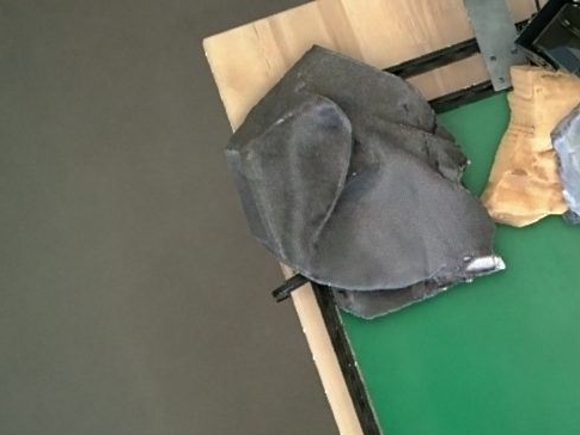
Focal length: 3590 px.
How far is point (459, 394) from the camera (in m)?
4.470
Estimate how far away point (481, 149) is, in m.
4.503
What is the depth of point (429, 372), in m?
4.472
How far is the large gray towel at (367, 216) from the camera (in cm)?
445.8
